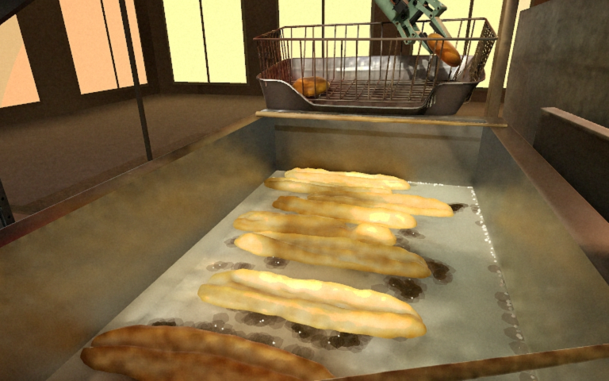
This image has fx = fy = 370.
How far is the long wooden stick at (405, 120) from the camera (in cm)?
71.7
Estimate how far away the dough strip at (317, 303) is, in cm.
43.9
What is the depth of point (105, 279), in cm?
41.1
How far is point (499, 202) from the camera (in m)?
0.553
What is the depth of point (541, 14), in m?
0.689
